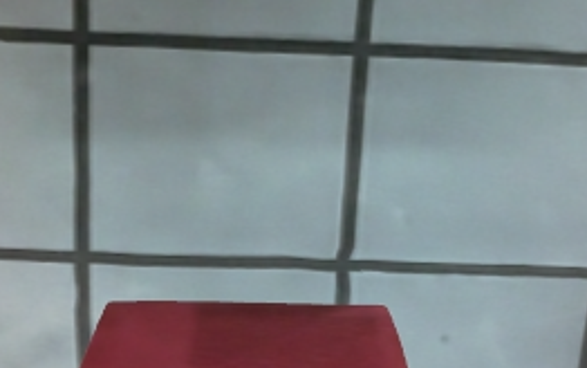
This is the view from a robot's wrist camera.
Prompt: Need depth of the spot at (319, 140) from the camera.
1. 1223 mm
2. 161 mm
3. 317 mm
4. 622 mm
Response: 2

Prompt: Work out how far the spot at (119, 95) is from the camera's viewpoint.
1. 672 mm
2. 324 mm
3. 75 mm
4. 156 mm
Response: 4

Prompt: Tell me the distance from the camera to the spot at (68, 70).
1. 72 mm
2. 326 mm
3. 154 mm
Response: 3

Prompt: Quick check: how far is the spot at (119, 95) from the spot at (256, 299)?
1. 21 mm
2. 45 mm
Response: 2

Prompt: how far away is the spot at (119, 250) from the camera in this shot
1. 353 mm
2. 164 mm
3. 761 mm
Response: 2

